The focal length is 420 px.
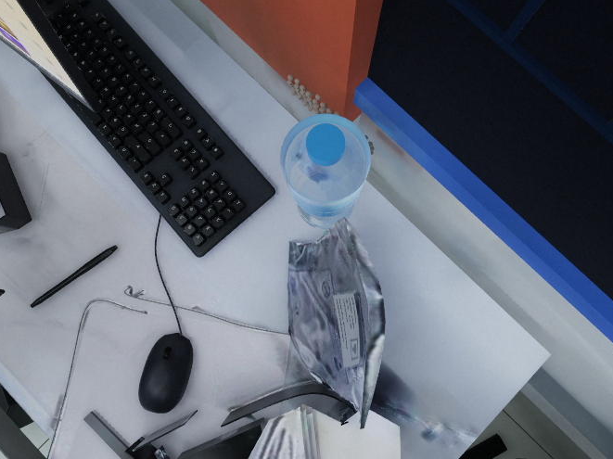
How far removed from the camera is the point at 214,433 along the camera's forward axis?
0.576m

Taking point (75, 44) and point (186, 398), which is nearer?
point (186, 398)

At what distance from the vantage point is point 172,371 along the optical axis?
1.838 ft

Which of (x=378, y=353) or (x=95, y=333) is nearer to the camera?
(x=378, y=353)

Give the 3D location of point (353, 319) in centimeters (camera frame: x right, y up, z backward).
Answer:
(5.3, -10.1, -46.6)

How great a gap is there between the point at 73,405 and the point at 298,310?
0.336 meters

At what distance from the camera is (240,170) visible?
60.8 centimetres

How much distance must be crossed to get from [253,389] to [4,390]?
86.7cm

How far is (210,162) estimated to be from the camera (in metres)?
0.611

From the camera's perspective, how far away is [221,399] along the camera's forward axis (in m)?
0.581

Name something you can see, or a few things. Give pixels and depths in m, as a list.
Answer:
- black keyboard [197, 197]: 0.602 m
- silver bag [350, 289]: 0.484 m
- black mouse [165, 395]: 0.557 m

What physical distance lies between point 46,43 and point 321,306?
1.343 ft

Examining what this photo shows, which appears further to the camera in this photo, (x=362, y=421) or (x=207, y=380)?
(x=207, y=380)

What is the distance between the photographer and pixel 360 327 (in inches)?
18.22

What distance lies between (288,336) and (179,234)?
211mm

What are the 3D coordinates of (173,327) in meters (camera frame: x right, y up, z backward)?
(-0.186, -0.138, -0.596)

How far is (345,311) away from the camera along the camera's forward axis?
48.3 centimetres

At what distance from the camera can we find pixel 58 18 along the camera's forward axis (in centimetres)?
64.1
